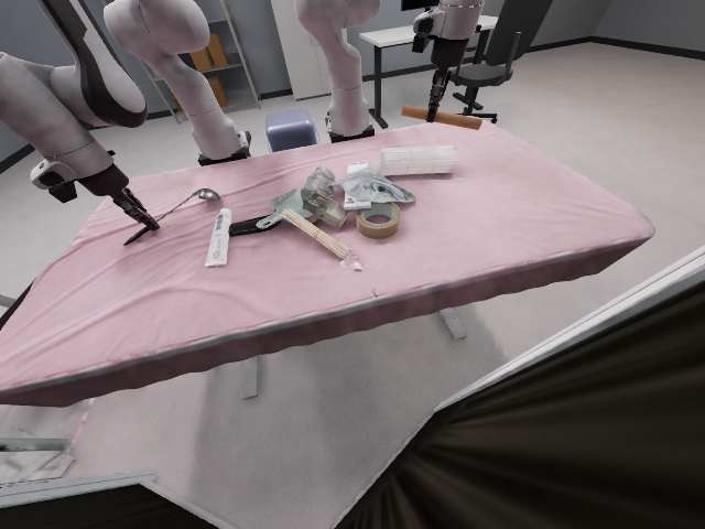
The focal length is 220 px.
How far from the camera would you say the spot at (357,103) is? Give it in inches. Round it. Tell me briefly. Roughly 31 inches.
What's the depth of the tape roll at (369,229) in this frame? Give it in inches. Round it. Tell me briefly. I'd say 20 inches.
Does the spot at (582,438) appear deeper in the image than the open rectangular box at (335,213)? No
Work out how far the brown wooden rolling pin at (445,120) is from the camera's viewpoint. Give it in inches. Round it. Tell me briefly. The depth is 25 inches.
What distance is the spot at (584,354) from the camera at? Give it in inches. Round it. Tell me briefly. Approximately 9 inches.
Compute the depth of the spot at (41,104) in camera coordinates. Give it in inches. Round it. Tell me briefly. 15 inches or so.
